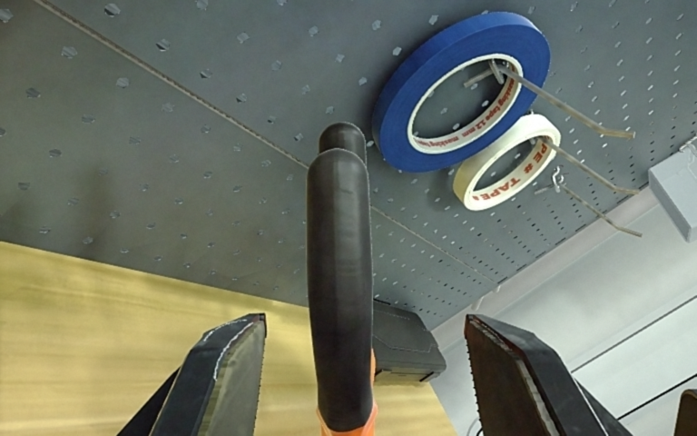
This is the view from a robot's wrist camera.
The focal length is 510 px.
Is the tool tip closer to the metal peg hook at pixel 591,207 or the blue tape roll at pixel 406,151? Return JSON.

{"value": "blue tape roll"}

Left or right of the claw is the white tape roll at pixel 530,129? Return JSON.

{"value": "right"}

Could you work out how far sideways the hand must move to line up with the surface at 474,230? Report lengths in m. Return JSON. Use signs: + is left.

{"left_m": -0.125}

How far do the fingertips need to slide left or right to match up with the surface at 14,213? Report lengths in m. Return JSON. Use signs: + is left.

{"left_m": 0.171}

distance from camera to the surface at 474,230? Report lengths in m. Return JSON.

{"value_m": 0.521}

